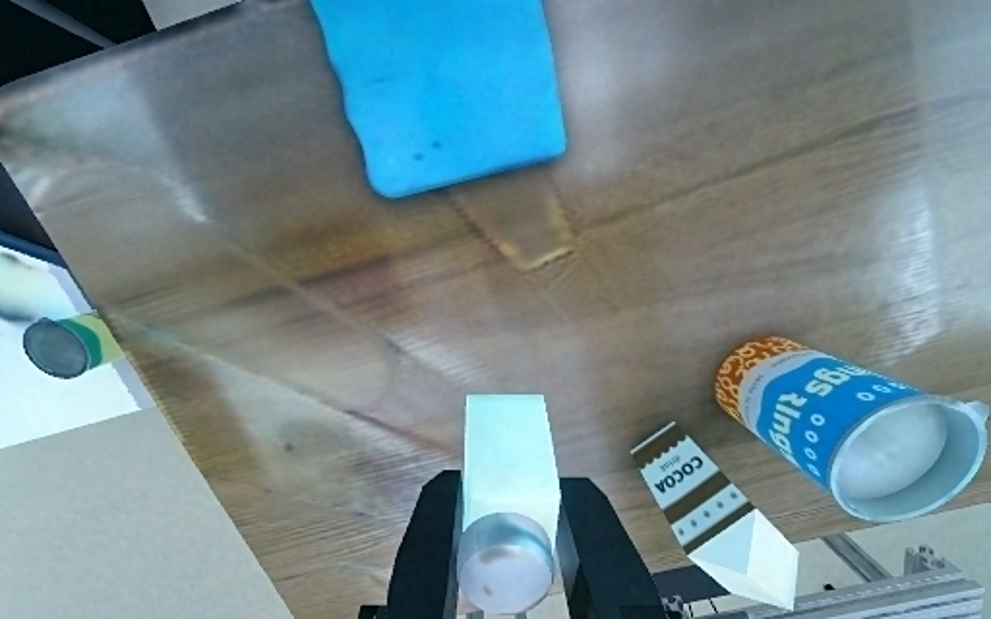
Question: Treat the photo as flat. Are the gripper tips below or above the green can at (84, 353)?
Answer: below

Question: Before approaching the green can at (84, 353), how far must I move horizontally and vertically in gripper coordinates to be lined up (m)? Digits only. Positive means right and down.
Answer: (-0.393, 0.079)

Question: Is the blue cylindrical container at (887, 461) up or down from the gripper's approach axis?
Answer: down

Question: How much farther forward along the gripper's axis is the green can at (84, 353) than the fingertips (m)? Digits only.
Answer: 0.185

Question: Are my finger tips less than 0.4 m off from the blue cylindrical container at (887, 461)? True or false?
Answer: true

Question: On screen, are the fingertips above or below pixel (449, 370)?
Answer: below

